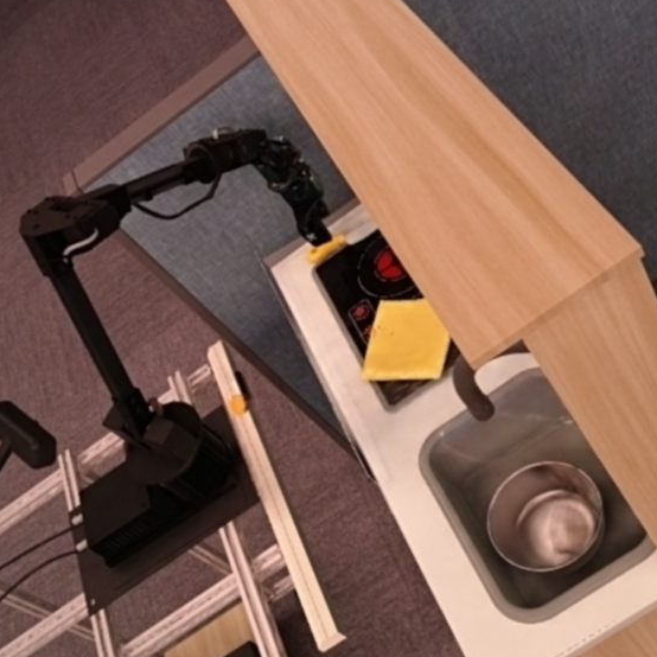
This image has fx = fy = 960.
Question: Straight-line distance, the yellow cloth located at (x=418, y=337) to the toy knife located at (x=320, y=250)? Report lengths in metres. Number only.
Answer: 0.22

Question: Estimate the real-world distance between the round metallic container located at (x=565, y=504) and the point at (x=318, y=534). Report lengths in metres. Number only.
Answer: 0.90

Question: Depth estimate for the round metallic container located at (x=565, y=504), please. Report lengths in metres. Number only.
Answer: 1.00

